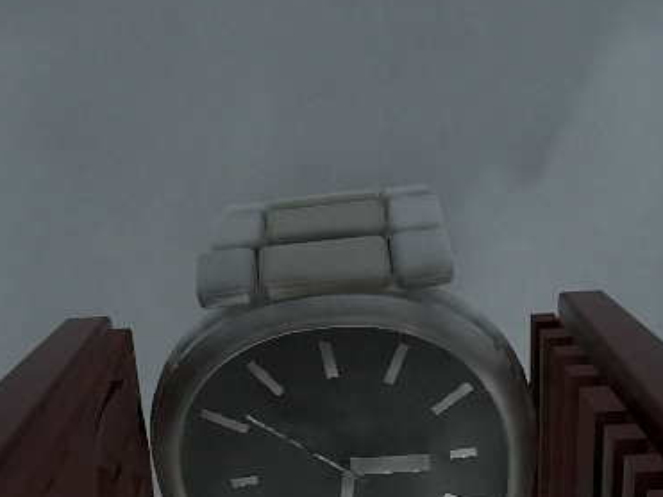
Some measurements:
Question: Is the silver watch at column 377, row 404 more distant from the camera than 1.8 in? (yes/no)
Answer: Yes

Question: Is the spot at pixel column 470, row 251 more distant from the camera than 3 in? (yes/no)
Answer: Yes

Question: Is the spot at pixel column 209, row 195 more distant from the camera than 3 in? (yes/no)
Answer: Yes

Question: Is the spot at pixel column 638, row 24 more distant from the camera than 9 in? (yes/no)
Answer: No

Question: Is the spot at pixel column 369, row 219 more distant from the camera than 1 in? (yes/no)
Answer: Yes

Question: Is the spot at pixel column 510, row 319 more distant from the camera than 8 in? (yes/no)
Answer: No

